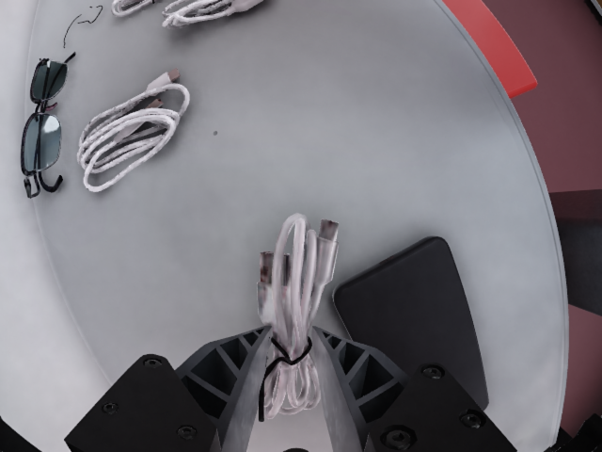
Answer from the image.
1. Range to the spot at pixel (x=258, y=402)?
Approximately 72 mm.
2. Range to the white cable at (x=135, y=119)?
Approximately 129 mm.
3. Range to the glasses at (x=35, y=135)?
Approximately 127 mm.
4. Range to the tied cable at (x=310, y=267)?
Approximately 94 mm.
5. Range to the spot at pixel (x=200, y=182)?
Approximately 149 mm.
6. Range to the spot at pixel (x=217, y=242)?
Approximately 150 mm.
